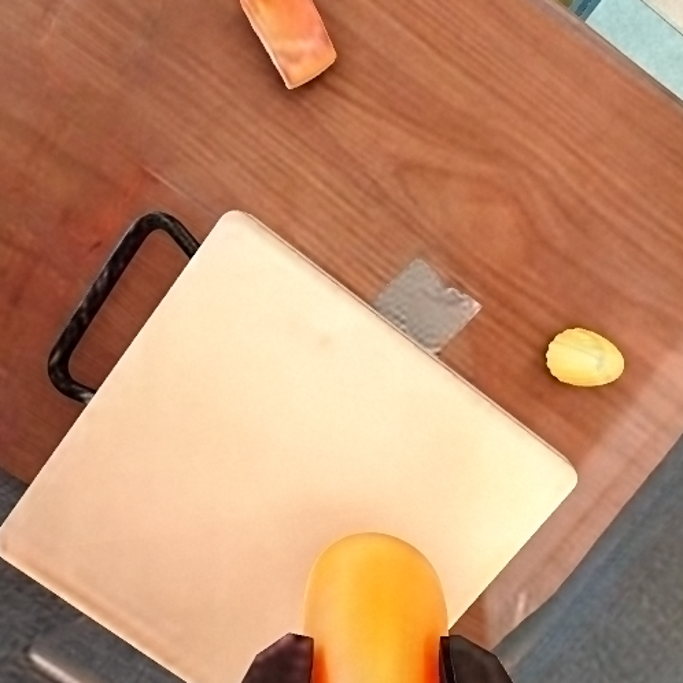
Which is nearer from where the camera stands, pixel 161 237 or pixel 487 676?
pixel 487 676

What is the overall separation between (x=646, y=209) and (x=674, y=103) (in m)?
0.055

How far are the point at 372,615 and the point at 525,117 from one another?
0.236 meters

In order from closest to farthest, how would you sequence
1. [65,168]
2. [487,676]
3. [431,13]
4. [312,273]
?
[487,676]
[312,273]
[431,13]
[65,168]

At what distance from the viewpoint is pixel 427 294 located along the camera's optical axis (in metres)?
0.224

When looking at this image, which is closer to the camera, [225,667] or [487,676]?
[487,676]

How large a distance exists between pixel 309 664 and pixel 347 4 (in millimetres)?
271

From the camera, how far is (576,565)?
0.233m

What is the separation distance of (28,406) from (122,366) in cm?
15.6

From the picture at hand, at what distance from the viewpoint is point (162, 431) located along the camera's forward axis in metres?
0.138

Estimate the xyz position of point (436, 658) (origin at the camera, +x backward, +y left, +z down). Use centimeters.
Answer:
(-7.9, -1.9, 6.3)

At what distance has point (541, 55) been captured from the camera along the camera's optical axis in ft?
0.683

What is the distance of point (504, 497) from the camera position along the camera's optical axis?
13.2 centimetres

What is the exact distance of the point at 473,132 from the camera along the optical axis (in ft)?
0.703

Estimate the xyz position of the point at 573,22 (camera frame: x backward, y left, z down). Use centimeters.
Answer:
(-20.6, -12.1, -16.5)

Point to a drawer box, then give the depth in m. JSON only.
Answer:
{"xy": [132, 497], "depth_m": 0.141}

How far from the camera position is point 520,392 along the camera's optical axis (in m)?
0.226

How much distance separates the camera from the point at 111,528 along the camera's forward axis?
14.2 centimetres
